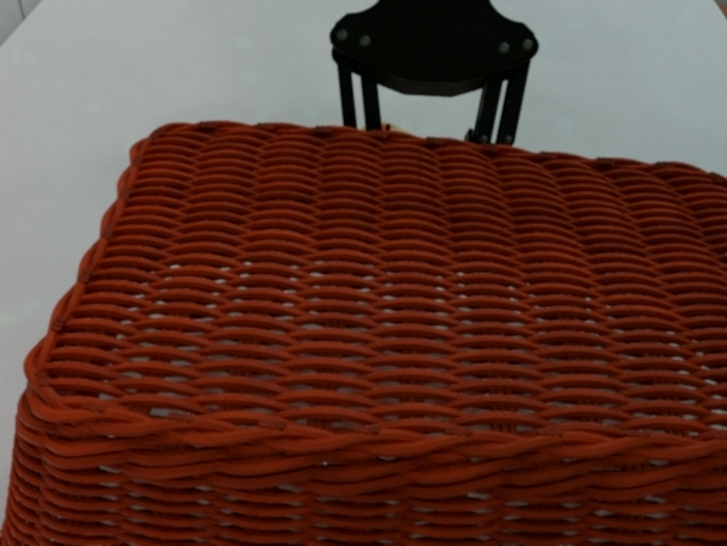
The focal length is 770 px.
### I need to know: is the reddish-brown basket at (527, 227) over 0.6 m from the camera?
no

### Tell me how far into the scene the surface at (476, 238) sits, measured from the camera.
0.252 m

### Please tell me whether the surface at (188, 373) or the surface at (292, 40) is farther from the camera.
the surface at (292, 40)

